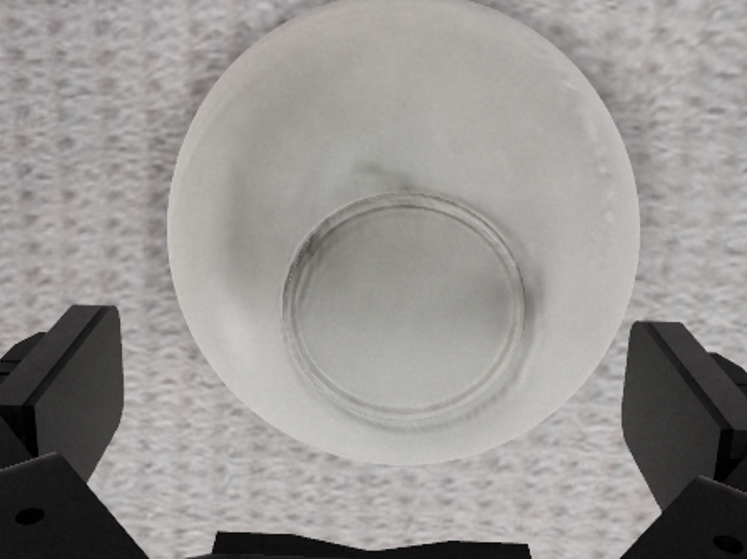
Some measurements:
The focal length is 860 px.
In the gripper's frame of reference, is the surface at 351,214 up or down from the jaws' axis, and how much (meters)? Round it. Up 0.02m.
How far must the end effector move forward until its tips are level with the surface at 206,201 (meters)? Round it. 0.04m.
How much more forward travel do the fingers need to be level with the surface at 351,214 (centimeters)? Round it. 2cm.
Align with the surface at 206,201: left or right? Left.
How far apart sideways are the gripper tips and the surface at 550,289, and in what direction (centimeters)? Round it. Right 4cm.
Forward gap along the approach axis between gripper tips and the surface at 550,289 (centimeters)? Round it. 3cm.
